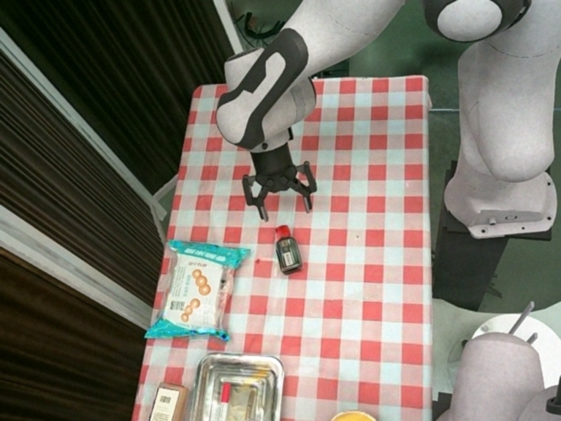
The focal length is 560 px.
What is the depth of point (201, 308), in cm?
119.5
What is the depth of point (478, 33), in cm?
62.3
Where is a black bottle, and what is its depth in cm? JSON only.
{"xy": [283, 254], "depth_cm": 121.6}
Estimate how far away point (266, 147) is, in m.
1.026
